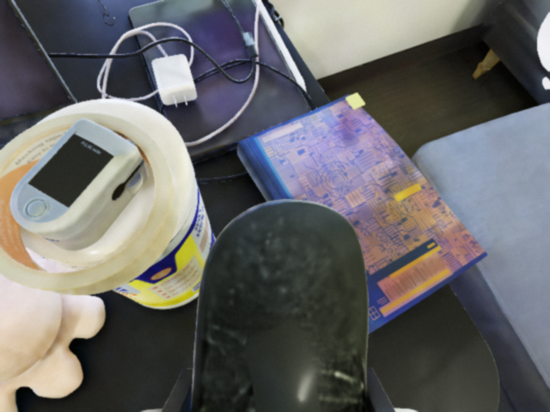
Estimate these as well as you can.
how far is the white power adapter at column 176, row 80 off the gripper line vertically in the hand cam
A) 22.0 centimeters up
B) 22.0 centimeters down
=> A) 22.0 centimeters up
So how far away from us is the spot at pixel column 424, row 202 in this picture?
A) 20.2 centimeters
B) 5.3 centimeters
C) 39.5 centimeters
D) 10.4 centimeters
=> C) 39.5 centimeters
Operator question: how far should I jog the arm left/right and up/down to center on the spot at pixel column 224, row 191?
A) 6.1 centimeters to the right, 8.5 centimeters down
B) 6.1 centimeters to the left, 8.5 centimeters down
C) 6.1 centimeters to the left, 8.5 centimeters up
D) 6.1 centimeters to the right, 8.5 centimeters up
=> C) 6.1 centimeters to the left, 8.5 centimeters up
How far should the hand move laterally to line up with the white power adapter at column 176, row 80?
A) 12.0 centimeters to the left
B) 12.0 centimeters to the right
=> A) 12.0 centimeters to the left
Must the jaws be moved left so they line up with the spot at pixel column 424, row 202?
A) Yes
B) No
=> B) No
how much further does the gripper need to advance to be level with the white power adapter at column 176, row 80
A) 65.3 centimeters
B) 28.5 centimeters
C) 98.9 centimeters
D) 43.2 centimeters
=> B) 28.5 centimeters
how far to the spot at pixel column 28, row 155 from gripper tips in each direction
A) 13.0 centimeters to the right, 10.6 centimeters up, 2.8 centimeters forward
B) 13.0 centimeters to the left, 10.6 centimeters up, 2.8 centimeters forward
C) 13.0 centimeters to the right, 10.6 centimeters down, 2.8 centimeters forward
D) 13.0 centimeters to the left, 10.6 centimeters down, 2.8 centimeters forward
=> B) 13.0 centimeters to the left, 10.6 centimeters up, 2.8 centimeters forward
